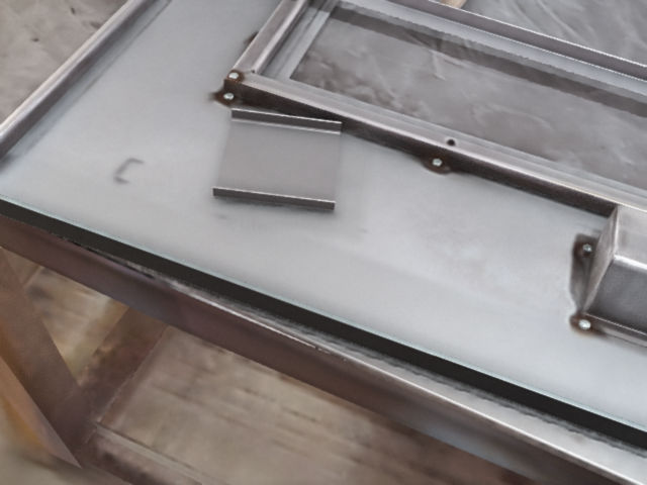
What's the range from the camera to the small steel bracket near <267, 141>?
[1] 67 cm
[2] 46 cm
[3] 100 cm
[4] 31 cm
2

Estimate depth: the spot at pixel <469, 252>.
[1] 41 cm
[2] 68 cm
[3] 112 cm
1

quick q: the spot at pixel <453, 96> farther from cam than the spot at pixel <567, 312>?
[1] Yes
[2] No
1

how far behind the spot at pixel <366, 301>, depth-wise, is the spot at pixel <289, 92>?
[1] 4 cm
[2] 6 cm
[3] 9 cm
3

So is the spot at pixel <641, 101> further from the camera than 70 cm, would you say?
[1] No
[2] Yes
1

